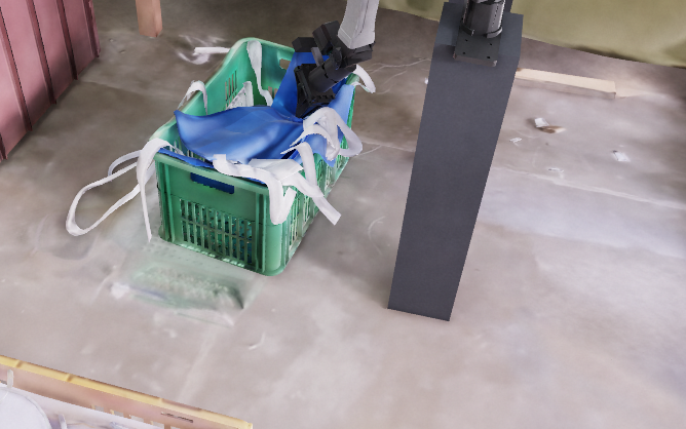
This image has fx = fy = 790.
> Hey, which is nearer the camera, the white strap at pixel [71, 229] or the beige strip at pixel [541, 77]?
the white strap
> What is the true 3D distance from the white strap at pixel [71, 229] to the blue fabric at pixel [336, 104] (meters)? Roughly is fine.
~0.7m
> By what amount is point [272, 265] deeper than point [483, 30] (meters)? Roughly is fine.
~0.5m
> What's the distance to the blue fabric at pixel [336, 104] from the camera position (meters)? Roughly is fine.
~1.8m
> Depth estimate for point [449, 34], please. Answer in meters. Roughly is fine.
~1.3m
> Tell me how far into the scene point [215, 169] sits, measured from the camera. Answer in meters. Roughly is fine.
~1.7m
